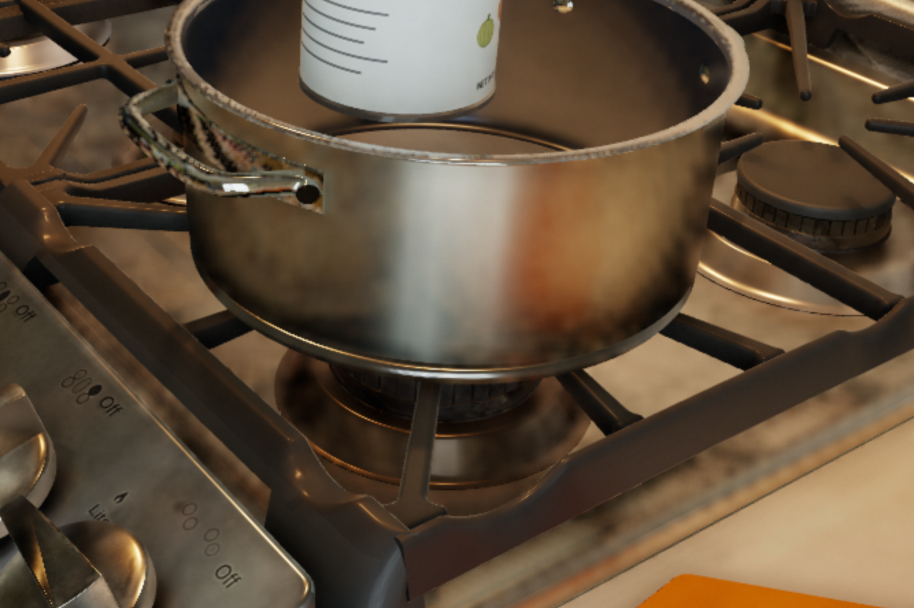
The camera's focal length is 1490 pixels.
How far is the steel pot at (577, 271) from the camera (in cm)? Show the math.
Real size ≈ 20.7 cm
Opposite edges: (157, 87), (707, 225)
Size in the image = √((707 − 157)² + (225 − 87)²) = 567 px
Distance = focal length × real size / size in the image = 1490 × 20.7 / 567 = 54.4 cm
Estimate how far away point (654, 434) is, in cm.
49.7
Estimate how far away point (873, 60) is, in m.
0.869
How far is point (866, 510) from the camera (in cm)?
52.8
